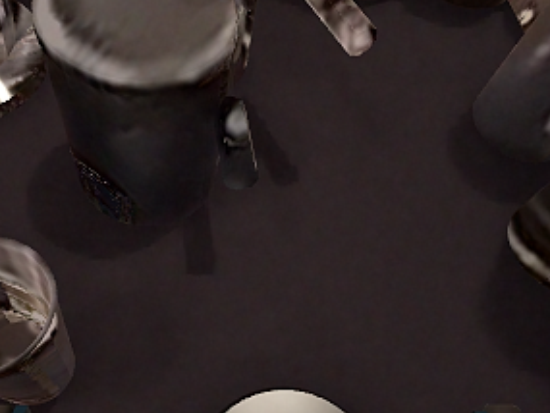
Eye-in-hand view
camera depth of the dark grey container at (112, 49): 15.5 cm
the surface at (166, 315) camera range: 20.4 cm
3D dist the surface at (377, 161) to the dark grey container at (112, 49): 15.7 cm
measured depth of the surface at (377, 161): 27.1 cm
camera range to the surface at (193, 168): 20.2 cm
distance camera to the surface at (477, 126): 29.6 cm
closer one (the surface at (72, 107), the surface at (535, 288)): The surface at (72, 107)
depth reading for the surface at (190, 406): 18.6 cm
